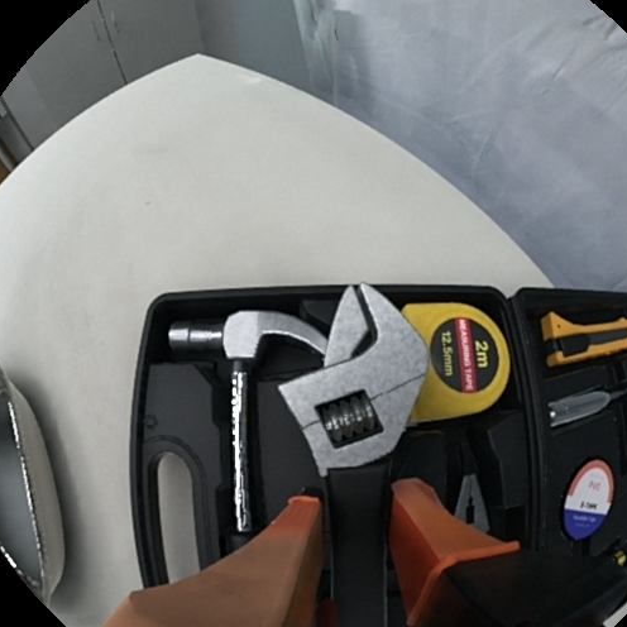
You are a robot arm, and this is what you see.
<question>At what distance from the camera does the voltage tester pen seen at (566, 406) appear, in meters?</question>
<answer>0.107</answer>
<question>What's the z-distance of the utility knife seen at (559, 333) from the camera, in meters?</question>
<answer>0.124</answer>
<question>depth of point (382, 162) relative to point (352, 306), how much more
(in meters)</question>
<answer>0.142</answer>
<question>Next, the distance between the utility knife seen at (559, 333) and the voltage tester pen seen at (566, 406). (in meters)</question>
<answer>0.045</answer>
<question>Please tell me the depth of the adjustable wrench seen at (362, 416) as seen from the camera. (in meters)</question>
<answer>0.076</answer>
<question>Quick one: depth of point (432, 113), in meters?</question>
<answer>0.266</answer>
